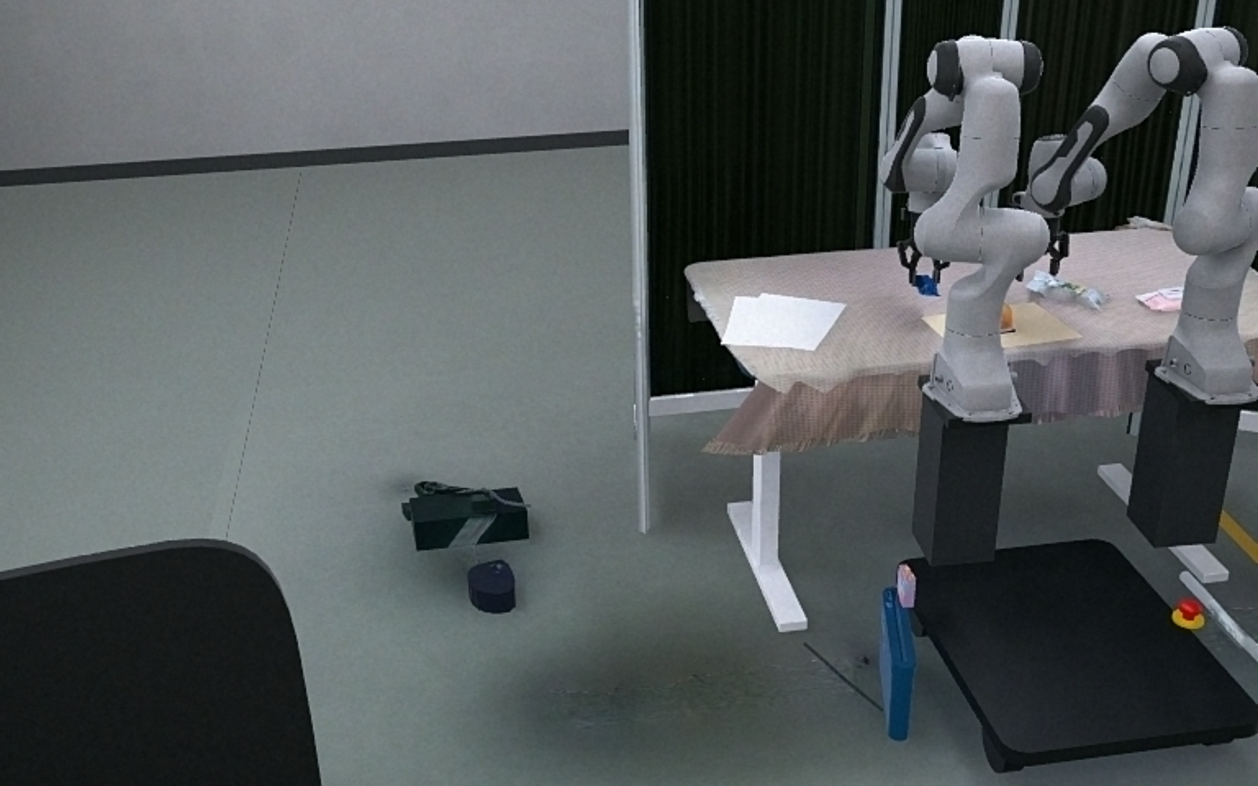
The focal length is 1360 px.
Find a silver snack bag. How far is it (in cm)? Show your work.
Position in the image: (1052, 285)
Opposite edges: (1032, 280), (1102, 302)
Apparent size = sqrt((1102 - 1032)**2 + (302 - 280)**2) = 73 px
Actual size ~ 17.6 cm
Distance = focal length * actual size / apparent size = 1360 * 17.6 / 73 = 327.9 cm
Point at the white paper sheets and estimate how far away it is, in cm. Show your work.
Position in the image: (777, 321)
Opposite edges: (728, 317), (831, 324)
Apparent size = sqrt((831 - 728)**2 + (324 - 317)**2) = 103 px
Actual size ~ 24.2 cm
Distance = focal length * actual size / apparent size = 1360 * 24.2 / 103 = 319.5 cm
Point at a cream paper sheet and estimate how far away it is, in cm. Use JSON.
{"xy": [1039, 331], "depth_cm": 311.4}
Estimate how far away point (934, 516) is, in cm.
288.3
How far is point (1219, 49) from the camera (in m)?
2.63
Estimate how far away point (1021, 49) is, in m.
2.63
